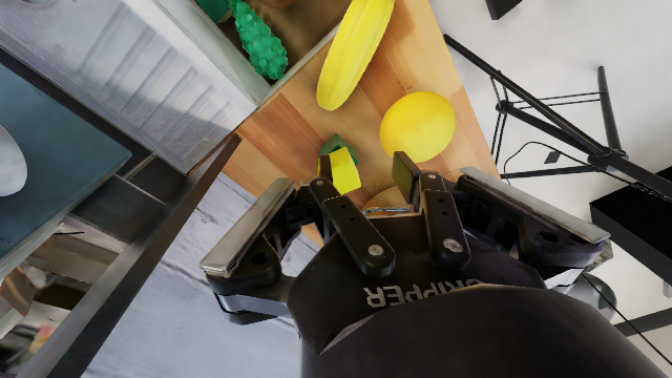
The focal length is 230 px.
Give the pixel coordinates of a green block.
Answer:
(334, 146)

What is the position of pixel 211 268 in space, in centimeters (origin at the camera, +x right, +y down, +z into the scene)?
(-3.8, 2.5, 7.1)

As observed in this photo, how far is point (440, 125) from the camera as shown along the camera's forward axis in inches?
7.19

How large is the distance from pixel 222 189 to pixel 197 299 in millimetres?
112

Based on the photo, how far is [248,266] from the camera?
75 mm

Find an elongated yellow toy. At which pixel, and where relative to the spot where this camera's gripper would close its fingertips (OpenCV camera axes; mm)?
(368, 24), offset (3, -94, -10)

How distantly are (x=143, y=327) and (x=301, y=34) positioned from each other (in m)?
0.295

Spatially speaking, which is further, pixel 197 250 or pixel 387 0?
pixel 197 250

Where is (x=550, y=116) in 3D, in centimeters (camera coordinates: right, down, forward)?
(50.2, -17.1, 54.1)

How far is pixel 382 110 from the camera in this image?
8.92 inches

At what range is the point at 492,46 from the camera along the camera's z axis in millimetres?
708

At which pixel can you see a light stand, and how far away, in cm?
(601, 160), 49.8 cm

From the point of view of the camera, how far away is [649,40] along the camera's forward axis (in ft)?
2.372

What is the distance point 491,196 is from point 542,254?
0.033 meters

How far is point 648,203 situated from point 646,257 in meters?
0.234

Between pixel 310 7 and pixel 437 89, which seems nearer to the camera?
pixel 437 89

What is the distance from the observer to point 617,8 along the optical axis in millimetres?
669

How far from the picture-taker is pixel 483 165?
271 mm

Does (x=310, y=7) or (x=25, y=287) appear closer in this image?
(x=310, y=7)

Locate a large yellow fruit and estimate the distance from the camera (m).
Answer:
[426,121], 0.180 m

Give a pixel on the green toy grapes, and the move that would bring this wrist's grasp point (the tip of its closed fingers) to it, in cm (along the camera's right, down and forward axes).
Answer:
[268,63], offset (-9.2, -11.7, 8.2)

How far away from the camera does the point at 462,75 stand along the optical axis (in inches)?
29.58
